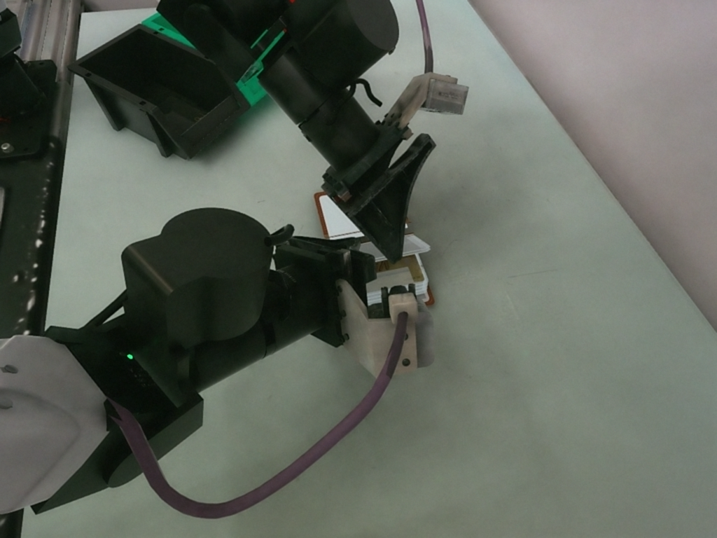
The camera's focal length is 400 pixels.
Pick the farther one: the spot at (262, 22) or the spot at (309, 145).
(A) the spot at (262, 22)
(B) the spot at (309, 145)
(B) the spot at (309, 145)
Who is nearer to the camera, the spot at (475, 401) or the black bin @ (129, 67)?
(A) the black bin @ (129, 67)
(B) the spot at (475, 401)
(B) the spot at (475, 401)
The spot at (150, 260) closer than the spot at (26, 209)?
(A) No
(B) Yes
(B) Yes
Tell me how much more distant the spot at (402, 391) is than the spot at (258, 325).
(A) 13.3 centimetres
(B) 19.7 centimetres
(A) 13.3 centimetres
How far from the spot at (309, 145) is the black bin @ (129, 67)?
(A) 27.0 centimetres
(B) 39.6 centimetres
(A) 27.0 centimetres
